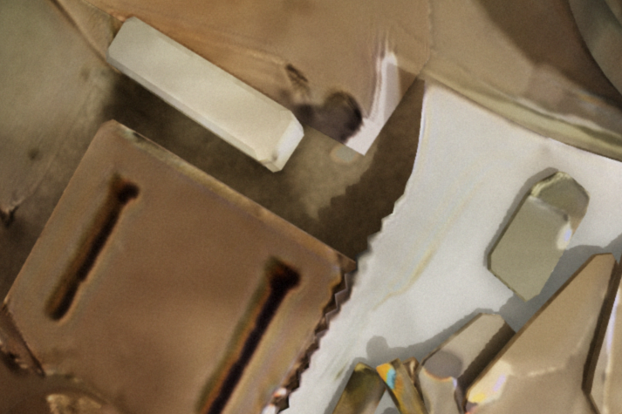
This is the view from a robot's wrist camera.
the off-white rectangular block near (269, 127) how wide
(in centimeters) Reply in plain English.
The off-white rectangular block near (269, 127) has a width of 3.5 centimeters.
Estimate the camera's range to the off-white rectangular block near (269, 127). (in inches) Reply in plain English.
The camera is separated from the off-white rectangular block near (269, 127) by 10.1 inches.
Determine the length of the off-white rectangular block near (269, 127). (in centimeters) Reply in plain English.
The span of the off-white rectangular block near (269, 127) along its longest direction is 14.0 centimeters.
